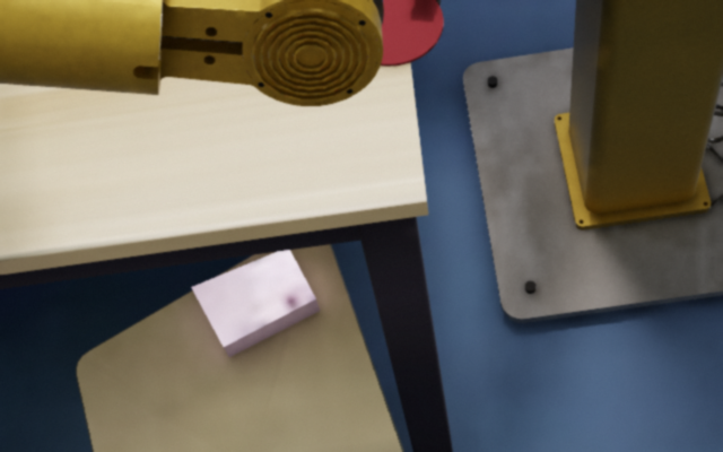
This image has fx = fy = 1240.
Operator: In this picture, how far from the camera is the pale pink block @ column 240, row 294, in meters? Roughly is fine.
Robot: From the lens, the pale pink block @ column 240, row 294 is about 1.3 m away.
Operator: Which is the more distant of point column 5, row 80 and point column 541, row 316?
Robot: Of point column 5, row 80 and point column 541, row 316, the more remote from the camera is point column 541, row 316.
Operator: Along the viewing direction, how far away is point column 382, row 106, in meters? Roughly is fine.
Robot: From the viewpoint of this photo, point column 382, row 106 is 1.1 m away.
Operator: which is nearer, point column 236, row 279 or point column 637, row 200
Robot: Between point column 236, row 279 and point column 637, row 200, the one closer to the camera is point column 236, row 279.
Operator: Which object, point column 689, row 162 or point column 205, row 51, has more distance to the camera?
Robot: Seen from the camera, of point column 689, row 162 and point column 205, row 51 the further one is point column 689, row 162.
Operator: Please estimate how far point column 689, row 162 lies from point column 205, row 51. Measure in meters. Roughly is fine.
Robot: A string stretched from point column 689, row 162 to point column 205, row 51 would measure 1.2 m.
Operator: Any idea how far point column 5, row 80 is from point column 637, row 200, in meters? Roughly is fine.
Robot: As the crow flies, point column 5, row 80 to point column 637, row 200 is 1.3 m.
